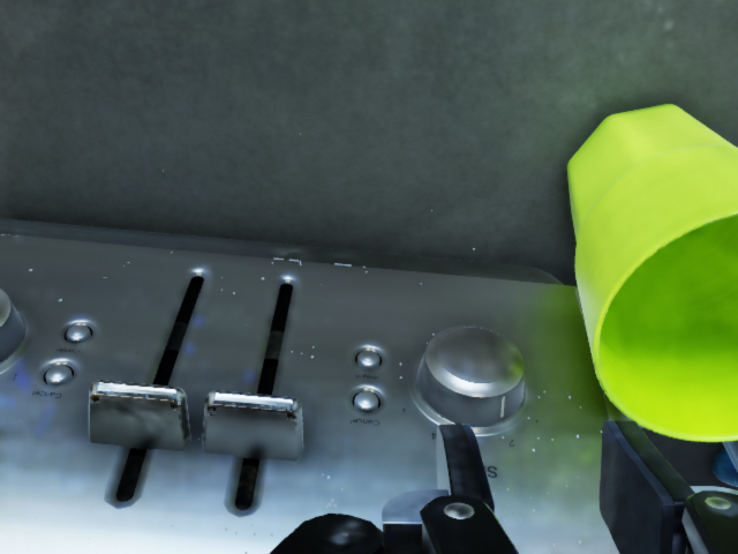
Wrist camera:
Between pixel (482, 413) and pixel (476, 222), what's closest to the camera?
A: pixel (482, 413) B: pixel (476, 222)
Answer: A
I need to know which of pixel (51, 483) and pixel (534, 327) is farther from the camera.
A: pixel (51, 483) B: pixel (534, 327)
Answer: B
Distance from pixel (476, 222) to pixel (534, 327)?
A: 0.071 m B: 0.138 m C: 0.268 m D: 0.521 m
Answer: A
